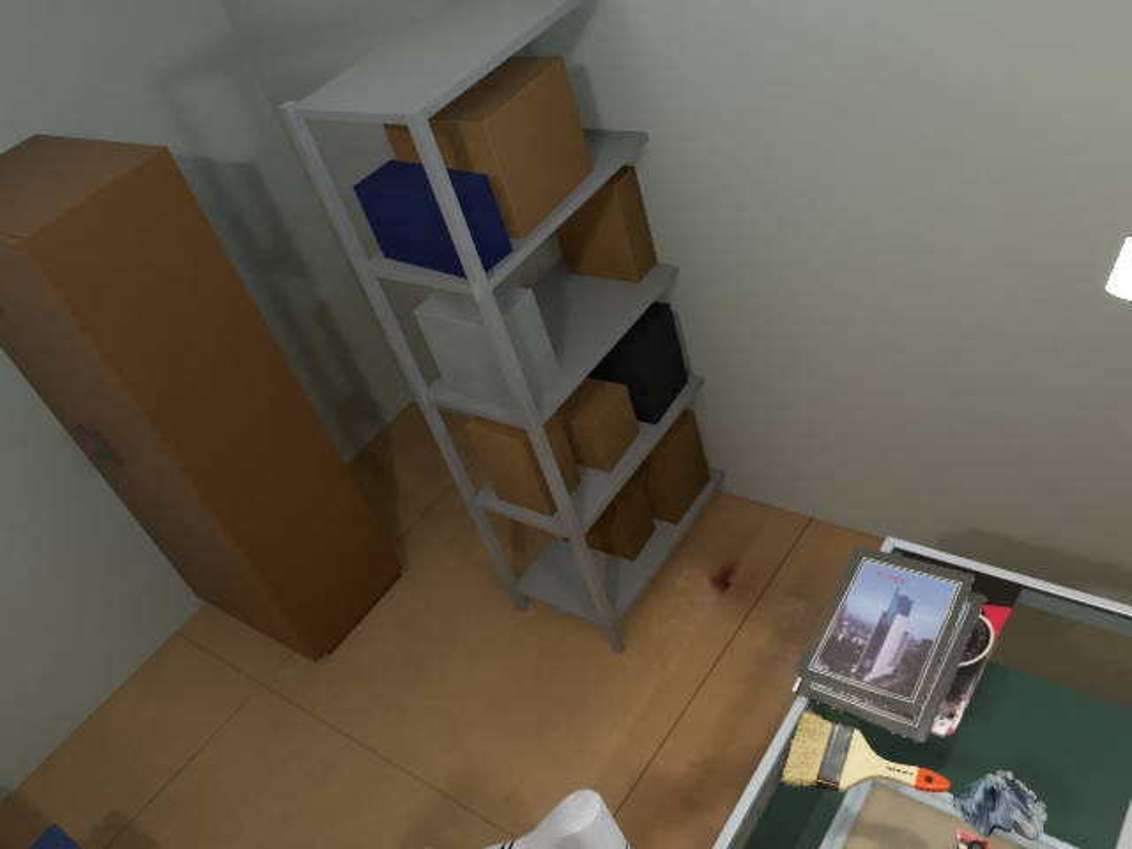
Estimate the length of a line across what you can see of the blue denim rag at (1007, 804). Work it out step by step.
Real size ≈ 9.1 cm
Opposite edges: (979, 833), (1024, 788)
Size in the image = sqrt((1024 - 979)^2 + (833 - 788)^2) = 64 px
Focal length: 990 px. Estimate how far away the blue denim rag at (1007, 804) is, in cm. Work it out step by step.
Distance from the camera = focal length * real size / size in the image = 990 * 9.1 / 64 = 140.8 cm
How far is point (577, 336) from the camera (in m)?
2.740
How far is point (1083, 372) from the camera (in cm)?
233.1
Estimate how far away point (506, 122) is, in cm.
222.1
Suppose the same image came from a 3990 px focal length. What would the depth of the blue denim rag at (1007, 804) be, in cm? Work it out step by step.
Distance from the camera = focal length * real size / size in the image = 3990 * 9.1 / 64 = 567.3 cm
